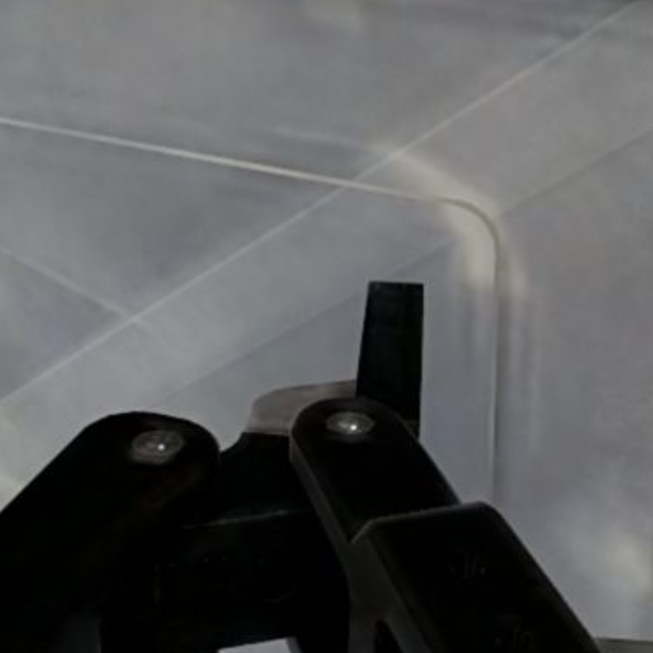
**Need depth of point [429, 315] from the camera. Give it in centimeters. Tell me briefly.**
About 32.7 cm.

**How far back from the lens is point [147, 147] in centimeters? Answer in a sentence.**
I'd estimate 34.5 cm.

**Please give distance of point [45, 431] from point [152, 345]. Give it in centimeters. Tell me briefly.**
Around 6.9 cm, point to point.

**Is point [650, 572] in excess of 80 cm from the lens?**
No.

**Any idea how far point [138, 419] is from point [512, 288] in centimeters? Tell me briefly.**
Best guess: 19.9 cm.

**At what distance from the camera does point [138, 419] appear in centimeters? Answer in a sentence.**
Point [138, 419] sits about 12.4 cm away.

**I want to know how far point [650, 572] is from point [429, 315]. Give it in centimeters. Answer in a sentence.**
My estimate is 9.0 cm.

**Give me the range from the camera to point [152, 345]. Give it in centimeters. Answer in a sentence.**
The camera is 38.4 cm from point [152, 345].

